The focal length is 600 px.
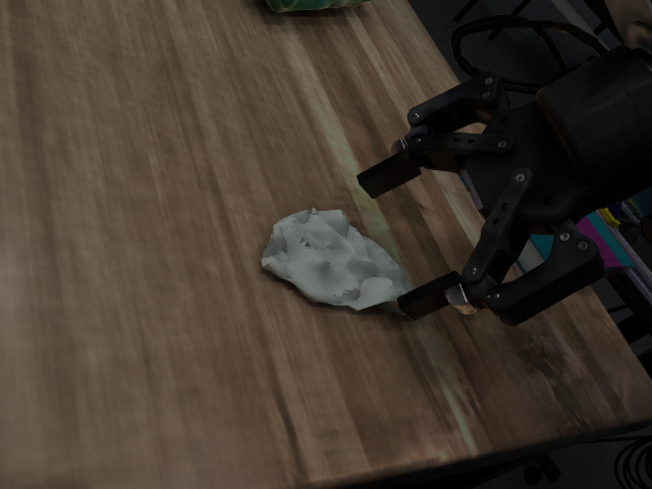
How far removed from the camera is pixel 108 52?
344 mm

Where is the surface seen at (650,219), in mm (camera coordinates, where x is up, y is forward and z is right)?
(15, 353, 191)

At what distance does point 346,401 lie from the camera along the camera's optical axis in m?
0.295

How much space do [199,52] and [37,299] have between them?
9.38 inches

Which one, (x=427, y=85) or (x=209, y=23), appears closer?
(x=209, y=23)

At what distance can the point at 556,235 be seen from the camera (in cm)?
29.7

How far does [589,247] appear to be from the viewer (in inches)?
11.28

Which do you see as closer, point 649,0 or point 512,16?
point 649,0

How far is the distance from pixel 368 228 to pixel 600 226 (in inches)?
15.84

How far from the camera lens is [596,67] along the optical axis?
0.301 m

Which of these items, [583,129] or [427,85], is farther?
[427,85]

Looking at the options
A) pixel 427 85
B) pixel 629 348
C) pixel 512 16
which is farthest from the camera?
pixel 427 85

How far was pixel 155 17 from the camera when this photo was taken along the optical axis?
399mm

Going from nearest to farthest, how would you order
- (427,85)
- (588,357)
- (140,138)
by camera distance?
(140,138)
(588,357)
(427,85)

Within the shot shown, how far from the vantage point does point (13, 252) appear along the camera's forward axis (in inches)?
9.07

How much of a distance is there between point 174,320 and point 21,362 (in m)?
0.066

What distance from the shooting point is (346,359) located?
31.4 centimetres

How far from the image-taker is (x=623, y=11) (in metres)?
0.309

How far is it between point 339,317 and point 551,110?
0.154m

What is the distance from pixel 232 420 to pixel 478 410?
0.577 ft

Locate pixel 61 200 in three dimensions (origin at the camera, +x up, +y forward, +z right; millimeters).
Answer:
(19, 260, -115)

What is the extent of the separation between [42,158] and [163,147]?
0.070 meters

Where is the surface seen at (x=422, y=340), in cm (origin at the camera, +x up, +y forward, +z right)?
(-5.9, 36.8, 5.9)
